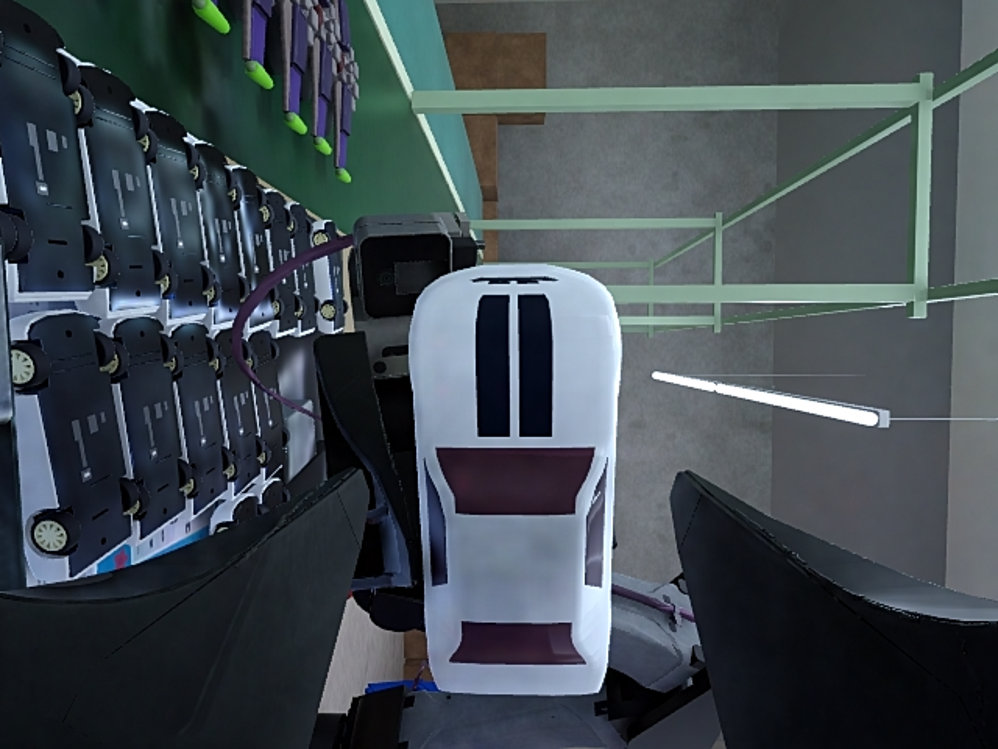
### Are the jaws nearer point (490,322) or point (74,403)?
Point (490,322)

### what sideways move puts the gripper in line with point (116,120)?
21.6 centimeters left

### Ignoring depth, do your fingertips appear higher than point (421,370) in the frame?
No

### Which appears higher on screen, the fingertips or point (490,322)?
Point (490,322)

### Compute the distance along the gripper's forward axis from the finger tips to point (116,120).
23.4 centimeters

